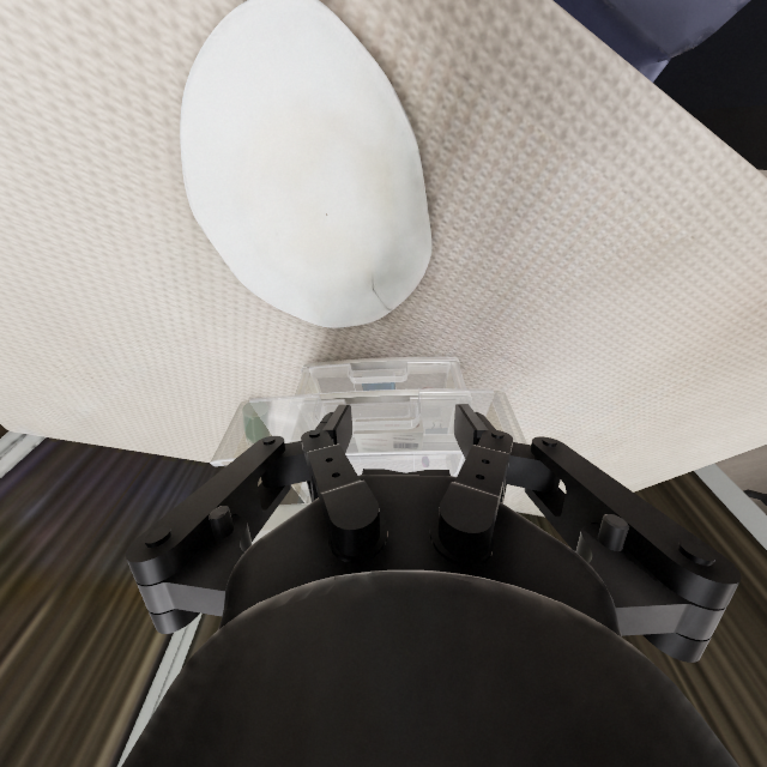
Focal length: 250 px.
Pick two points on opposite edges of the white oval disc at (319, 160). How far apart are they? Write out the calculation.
Actual size ≈ 18.0 cm
Edge pixels: (183, 180), (418, 146)
Size in pixels = √((418 − 183)² + (180 − 146)²) = 237 px
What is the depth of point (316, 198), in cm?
20.9
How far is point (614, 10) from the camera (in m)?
0.267
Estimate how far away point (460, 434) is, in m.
0.139
